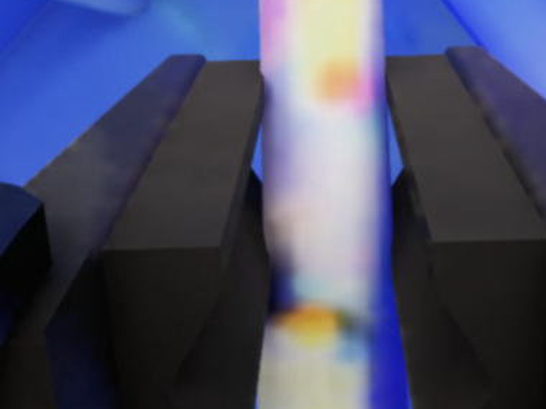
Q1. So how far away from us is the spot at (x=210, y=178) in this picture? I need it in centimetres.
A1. 6.8 centimetres

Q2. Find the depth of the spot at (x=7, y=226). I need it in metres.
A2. 0.047 metres

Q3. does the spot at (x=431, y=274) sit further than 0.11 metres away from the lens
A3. no

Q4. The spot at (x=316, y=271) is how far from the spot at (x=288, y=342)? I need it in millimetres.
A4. 8 millimetres

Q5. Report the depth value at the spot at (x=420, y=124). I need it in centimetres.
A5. 7.9 centimetres

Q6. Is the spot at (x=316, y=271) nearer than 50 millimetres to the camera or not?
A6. no

